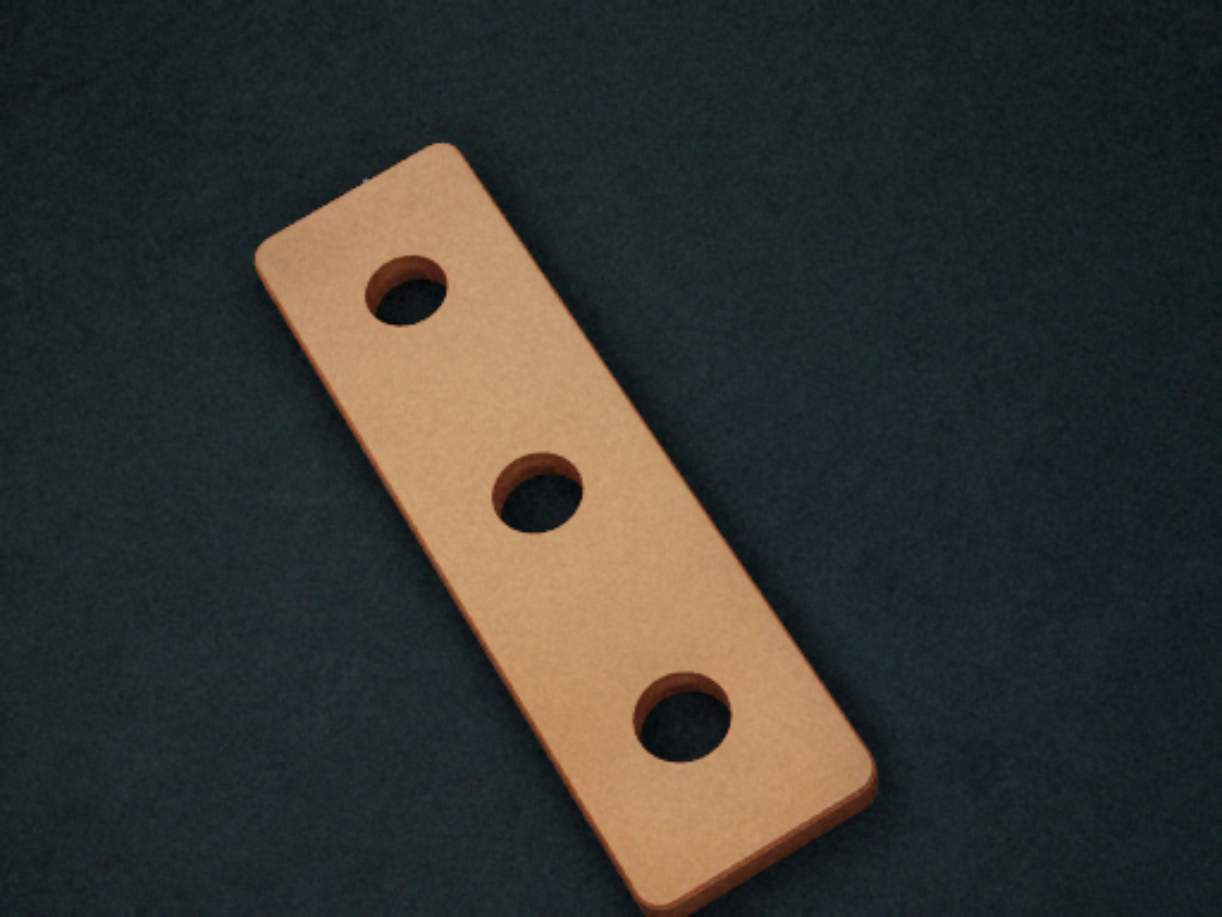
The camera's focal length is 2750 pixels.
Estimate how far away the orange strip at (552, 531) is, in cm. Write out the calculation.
True span: about 3.1 cm
Edge pixels: (449, 594), (670, 461)
Apparent span = sqrt((670 - 449)^2 + (594 - 461)^2) = 258 px
Distance from the camera = focal length * true span / apparent span = 2750 * 3.1 / 258 = 33.0 cm
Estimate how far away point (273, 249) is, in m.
0.361
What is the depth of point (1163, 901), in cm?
30.5
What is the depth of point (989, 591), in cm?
32.7
